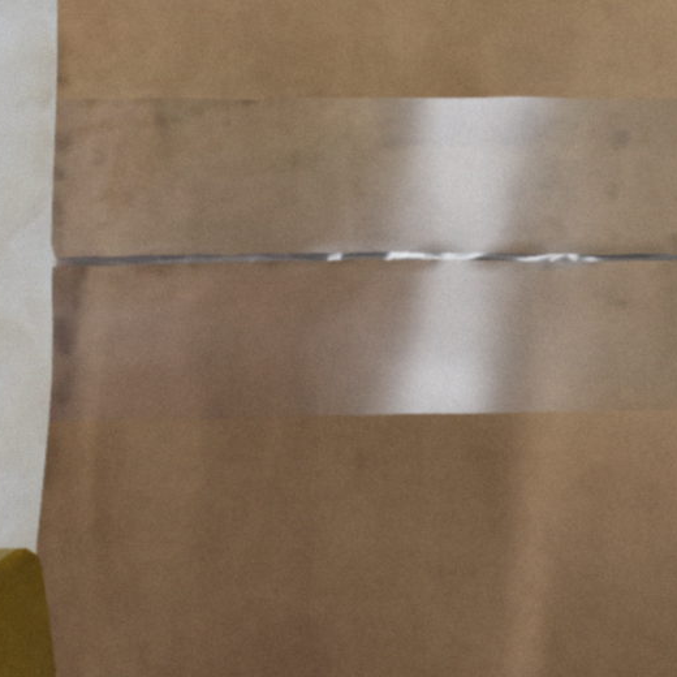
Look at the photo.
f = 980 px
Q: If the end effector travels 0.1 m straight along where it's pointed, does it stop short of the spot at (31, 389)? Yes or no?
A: Yes
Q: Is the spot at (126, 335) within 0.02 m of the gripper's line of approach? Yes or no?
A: No
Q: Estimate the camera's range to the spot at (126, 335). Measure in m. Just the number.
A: 0.135
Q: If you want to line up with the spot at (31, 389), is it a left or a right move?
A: left
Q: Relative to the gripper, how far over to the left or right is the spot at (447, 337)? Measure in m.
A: right by 0.006
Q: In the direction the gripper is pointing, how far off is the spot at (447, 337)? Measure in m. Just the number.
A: 0.063
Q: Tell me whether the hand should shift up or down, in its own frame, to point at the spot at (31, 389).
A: down
